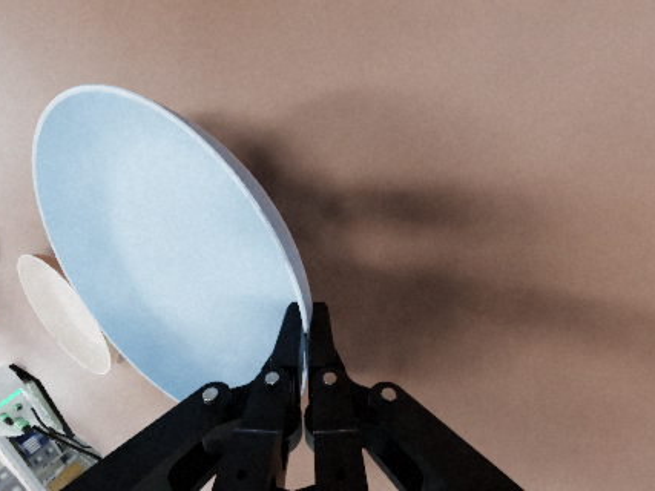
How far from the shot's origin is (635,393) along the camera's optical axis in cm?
15.9

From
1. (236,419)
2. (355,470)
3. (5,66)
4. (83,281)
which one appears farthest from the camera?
(5,66)

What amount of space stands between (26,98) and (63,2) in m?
0.133

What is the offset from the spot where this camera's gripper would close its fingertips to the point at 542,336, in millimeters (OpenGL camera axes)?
(128, -14, -24)

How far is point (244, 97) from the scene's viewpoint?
19.4 centimetres

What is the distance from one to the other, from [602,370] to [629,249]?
70 mm

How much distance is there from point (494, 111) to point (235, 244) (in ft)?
0.462

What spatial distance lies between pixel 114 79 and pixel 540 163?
300 mm

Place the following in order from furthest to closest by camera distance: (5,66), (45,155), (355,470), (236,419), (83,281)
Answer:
(5,66) → (83,281) → (45,155) → (236,419) → (355,470)

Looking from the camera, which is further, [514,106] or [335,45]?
[335,45]

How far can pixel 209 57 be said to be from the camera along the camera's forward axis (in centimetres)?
19.4

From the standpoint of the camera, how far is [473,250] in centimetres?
16.8

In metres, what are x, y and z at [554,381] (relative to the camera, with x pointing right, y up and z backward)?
(0.130, -0.078, -0.176)

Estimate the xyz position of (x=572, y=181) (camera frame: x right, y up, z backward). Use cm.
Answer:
(10.9, 2.8, -13.6)

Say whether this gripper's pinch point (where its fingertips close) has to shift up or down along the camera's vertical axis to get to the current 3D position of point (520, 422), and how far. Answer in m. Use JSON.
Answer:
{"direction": "down", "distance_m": 0.078}

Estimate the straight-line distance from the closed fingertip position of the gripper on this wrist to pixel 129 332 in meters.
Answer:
0.167

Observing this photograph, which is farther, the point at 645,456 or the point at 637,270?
the point at 645,456

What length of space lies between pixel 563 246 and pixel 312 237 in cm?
14.1

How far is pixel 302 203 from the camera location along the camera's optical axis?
20.6 cm

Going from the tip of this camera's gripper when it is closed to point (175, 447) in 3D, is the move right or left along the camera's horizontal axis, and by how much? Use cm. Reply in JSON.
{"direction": "left", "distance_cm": 3.2}

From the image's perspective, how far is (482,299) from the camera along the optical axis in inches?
6.94

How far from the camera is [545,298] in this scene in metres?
0.161

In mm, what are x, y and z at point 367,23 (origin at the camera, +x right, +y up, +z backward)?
(19, 107, -148)

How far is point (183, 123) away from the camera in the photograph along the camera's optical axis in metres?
0.110

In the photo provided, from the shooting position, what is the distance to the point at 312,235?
0.213m

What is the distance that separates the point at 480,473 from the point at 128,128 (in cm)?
20.2

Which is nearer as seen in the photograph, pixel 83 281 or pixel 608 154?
pixel 608 154
